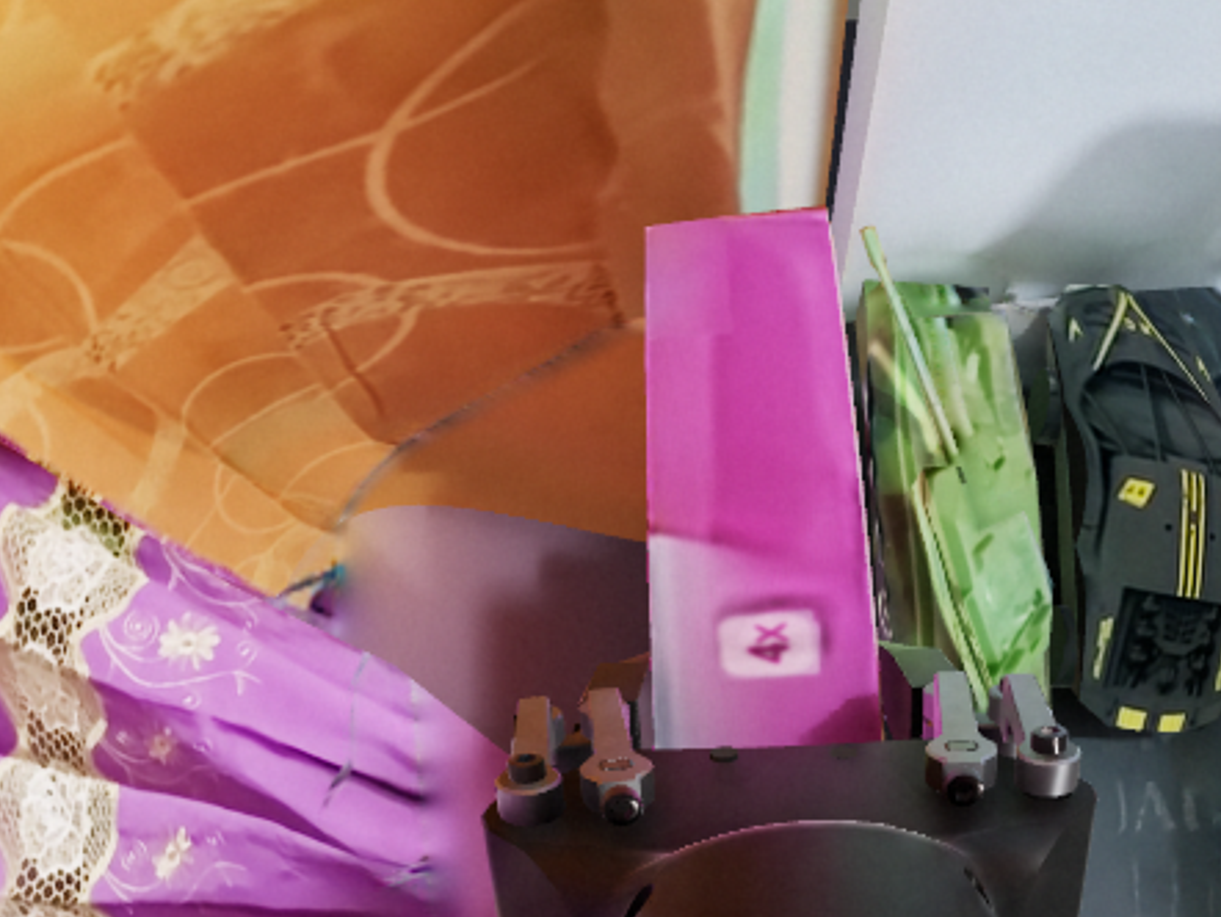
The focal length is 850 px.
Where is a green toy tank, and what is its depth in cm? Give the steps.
Pixel: (924, 421)
Endpoints: (867, 473), (1032, 461)
Apparent span = sqrt((1032 - 867)**2 + (473 - 461)**2) = 165 px
Physical span ~ 6.5 cm
Distance = focal length * physical span / apparent span = 850 * 6.5 / 165 = 33.5 cm
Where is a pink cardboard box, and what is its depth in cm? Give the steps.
Pixel: (741, 371)
Endpoints: (647, 482), (861, 473)
Apparent span = sqrt((861 - 647)**2 + (482 - 473)**2) = 214 px
Physical span ~ 5.4 cm
Distance = focal length * physical span / apparent span = 850 * 5.4 / 214 = 21.4 cm
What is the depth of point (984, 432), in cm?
31.1
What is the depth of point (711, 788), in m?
0.126
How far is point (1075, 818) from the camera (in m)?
0.108
